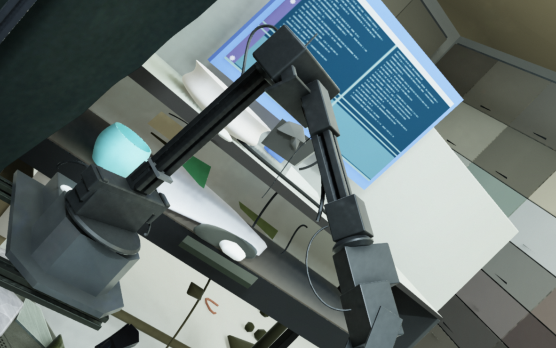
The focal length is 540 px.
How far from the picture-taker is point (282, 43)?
1.703 feet

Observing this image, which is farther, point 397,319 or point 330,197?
point 330,197

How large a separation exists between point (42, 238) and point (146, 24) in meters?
0.352

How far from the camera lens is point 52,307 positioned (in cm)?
59.0

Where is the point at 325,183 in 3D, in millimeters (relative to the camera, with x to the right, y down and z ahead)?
(44, 9, 502)

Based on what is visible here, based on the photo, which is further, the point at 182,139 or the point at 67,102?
the point at 67,102

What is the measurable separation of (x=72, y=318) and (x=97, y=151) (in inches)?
19.94

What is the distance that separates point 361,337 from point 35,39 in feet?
1.718

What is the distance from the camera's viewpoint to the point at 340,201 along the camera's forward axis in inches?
19.11

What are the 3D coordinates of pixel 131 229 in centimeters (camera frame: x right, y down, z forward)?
(-17.5, 6.6, 64.7)

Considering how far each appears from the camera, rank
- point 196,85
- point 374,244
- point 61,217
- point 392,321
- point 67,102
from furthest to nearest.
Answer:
point 196,85 → point 67,102 → point 61,217 → point 374,244 → point 392,321

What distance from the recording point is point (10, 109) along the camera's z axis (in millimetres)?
702

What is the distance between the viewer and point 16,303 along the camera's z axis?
843 millimetres

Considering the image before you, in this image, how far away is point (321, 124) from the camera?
0.518 meters

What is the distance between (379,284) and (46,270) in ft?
1.185

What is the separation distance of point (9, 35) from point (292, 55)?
369mm

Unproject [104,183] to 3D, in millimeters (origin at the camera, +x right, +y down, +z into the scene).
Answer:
(-183, 10, 571)

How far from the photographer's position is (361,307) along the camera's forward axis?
1.454 ft

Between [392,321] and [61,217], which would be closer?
[392,321]

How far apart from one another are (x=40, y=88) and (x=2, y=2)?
119 mm

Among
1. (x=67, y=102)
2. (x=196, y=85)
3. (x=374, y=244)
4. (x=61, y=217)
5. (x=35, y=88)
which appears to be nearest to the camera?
(x=374, y=244)

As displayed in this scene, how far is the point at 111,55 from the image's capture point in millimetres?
775

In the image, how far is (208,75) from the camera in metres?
1.084
